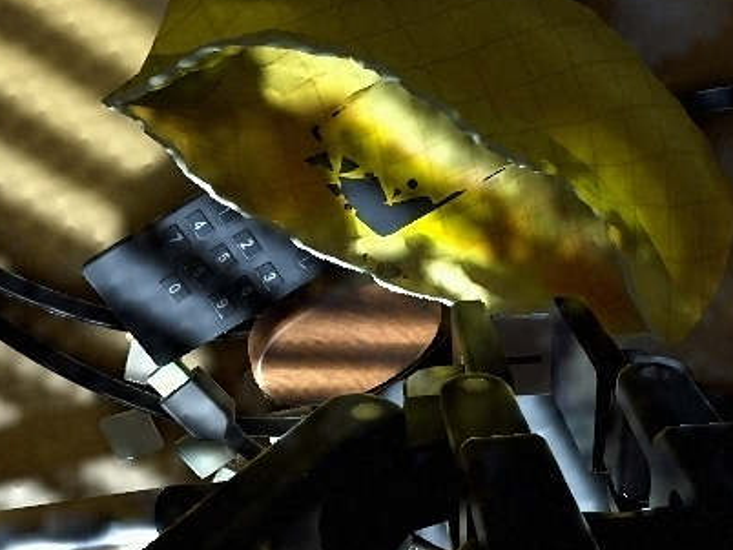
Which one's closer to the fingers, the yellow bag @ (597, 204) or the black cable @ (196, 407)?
the yellow bag
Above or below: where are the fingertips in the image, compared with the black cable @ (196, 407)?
above
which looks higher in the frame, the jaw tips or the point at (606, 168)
the point at (606, 168)
